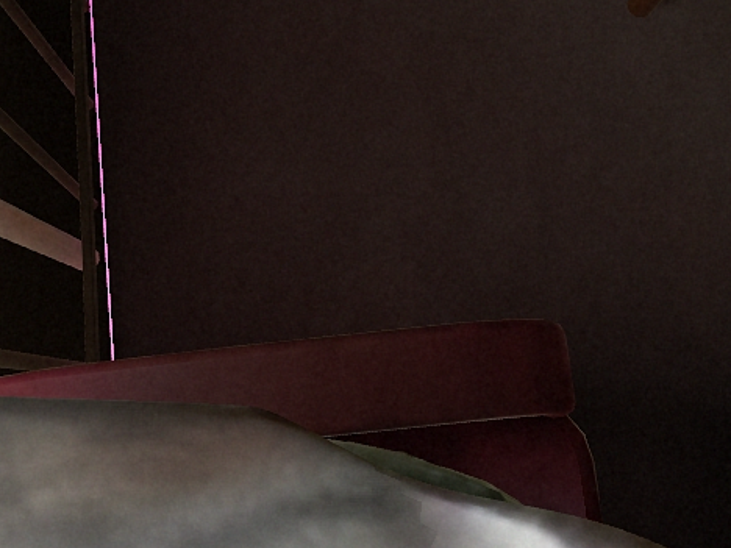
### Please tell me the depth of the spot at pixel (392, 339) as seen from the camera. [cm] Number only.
55.2

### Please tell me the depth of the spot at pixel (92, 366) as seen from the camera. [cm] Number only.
55.0

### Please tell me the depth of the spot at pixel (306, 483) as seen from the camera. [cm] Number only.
21.1

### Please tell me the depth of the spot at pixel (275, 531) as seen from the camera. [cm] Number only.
20.8

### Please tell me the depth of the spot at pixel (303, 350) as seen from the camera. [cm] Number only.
55.1

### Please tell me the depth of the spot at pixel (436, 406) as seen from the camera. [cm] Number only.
54.8

